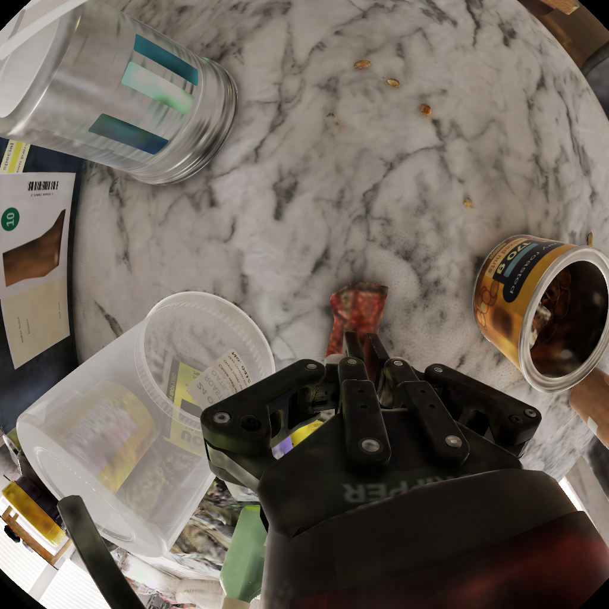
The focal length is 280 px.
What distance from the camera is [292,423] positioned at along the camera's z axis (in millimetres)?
112

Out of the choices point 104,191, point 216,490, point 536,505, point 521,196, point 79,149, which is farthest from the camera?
point 216,490

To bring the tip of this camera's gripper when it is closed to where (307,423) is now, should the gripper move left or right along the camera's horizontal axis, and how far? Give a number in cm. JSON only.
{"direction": "left", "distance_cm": 3.2}

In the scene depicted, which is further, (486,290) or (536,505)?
(486,290)

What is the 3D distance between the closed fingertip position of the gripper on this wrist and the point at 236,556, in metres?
0.240

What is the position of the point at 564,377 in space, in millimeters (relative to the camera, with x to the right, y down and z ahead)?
(153, 43, 112)

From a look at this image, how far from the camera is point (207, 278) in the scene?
0.183 m

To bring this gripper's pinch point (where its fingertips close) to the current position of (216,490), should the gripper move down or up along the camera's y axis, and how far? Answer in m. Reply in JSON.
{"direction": "down", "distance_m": 0.168}

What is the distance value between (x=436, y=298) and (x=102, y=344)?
0.282 m

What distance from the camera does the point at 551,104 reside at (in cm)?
11.2

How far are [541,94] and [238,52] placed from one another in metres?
0.220

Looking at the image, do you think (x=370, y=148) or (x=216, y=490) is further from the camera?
(x=216, y=490)

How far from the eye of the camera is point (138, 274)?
0.621 ft

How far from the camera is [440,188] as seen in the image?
14.9cm

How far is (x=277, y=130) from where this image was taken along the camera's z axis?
150mm

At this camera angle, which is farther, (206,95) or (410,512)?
(206,95)

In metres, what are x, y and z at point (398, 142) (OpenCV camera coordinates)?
(0.057, -0.097, 0.144)

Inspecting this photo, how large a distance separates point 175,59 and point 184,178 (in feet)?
0.278

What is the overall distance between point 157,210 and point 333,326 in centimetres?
14.7

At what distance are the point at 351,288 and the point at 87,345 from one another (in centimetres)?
25.5

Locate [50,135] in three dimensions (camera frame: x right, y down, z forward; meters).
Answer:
(-0.096, -0.064, 0.062)

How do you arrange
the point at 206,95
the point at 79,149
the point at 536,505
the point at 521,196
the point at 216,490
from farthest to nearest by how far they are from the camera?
1. the point at 216,490
2. the point at 521,196
3. the point at 206,95
4. the point at 79,149
5. the point at 536,505

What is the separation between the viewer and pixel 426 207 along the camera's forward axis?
15.4 centimetres

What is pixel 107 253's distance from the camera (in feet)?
0.615

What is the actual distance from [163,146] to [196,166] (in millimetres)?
37

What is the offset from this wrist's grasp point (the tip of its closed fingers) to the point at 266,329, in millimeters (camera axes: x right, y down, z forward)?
(-59, -9, 22)

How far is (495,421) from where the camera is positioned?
8.3 centimetres
